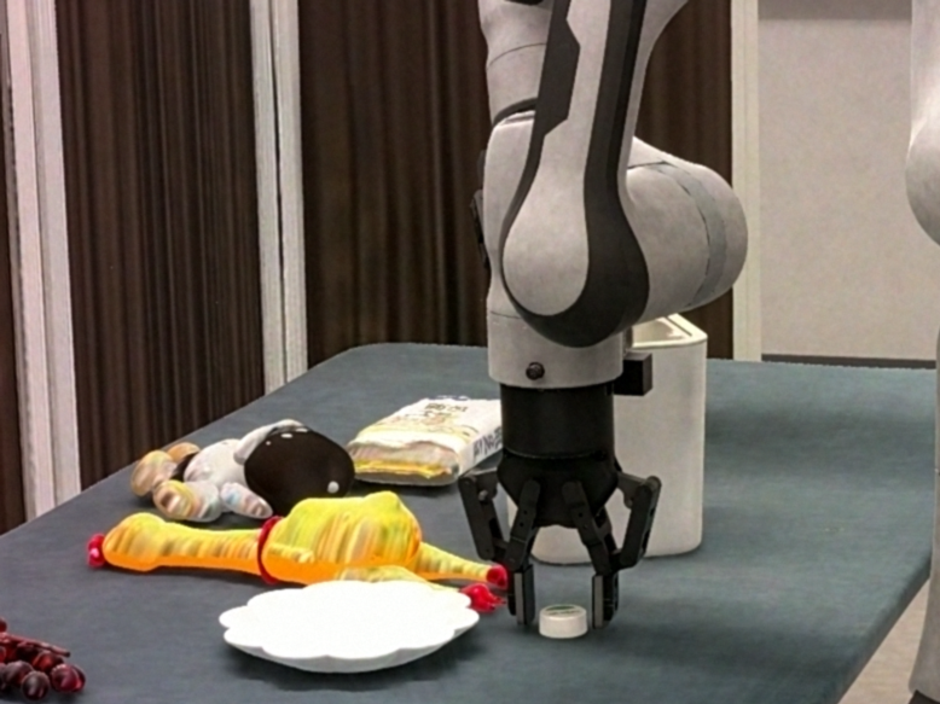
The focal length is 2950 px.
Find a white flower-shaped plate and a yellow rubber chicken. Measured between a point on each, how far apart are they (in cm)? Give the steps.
White flower-shaped plate: at (334, 617), depth: about 200.8 cm
Yellow rubber chicken: at (342, 550), depth: about 205.2 cm
Difference across the image: about 4.4 cm
Depth difference = 205.2 - 200.8 = 4.4 cm
Distance = sqrt(difference across the image^2 + depth difference^2) = sqrt(4.4^2 + 4.4^2) = 6.2 cm
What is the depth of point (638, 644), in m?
1.966
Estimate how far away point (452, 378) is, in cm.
276.3
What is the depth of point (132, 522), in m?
2.133
